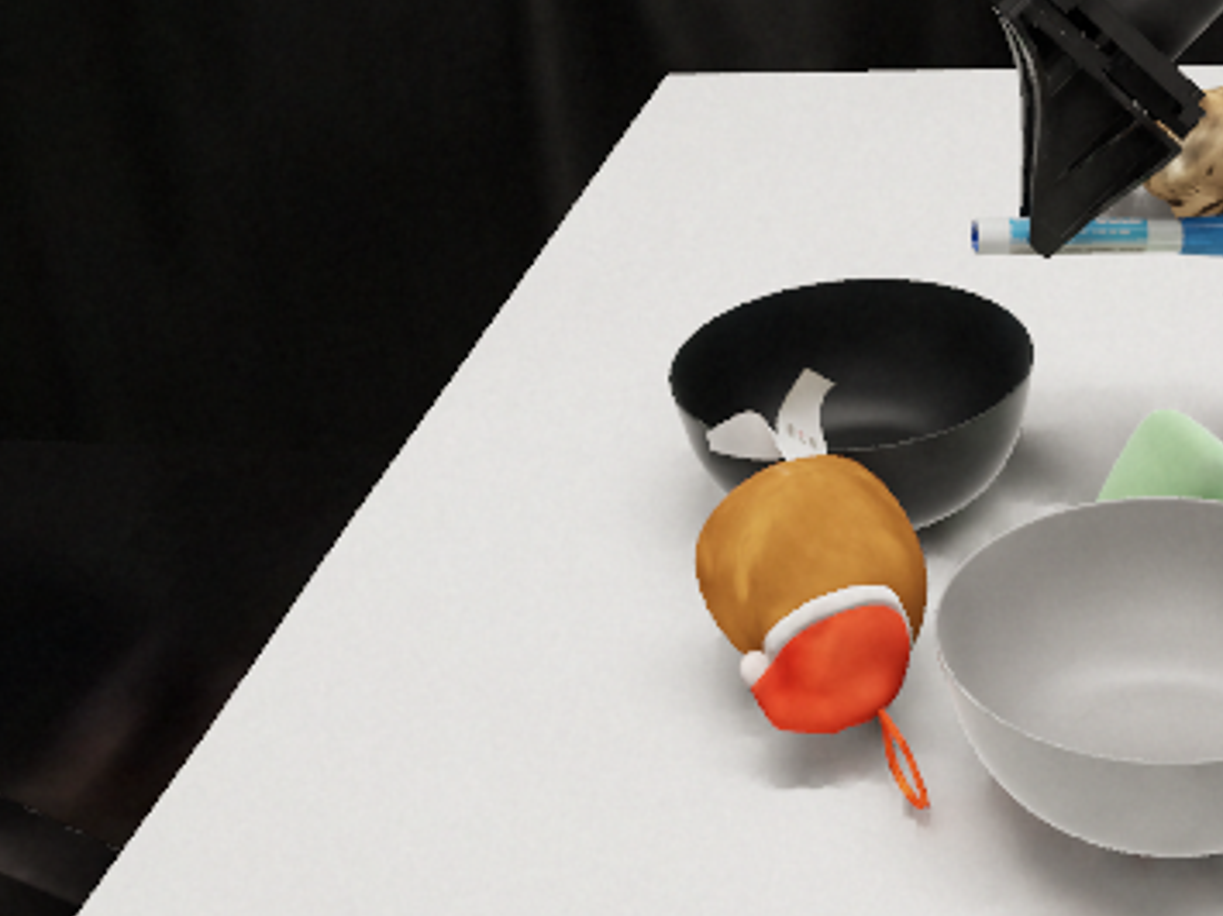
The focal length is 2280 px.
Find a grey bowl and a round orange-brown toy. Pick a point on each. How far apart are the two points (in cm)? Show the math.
Grey bowl: pixel (1217, 731), depth ≈ 89.1 cm
Round orange-brown toy: pixel (825, 607), depth ≈ 89.5 cm
Offset in the image plane ≈ 16.0 cm
Depth offset = 89.5 - 89.1 = 0.4 cm
Total distance = √(offset in the image plane² + depth offset²) = √(16.0² + 0.4²) = 16.0 cm
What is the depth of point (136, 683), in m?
1.778
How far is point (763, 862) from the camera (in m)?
0.858
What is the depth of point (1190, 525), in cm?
92.9
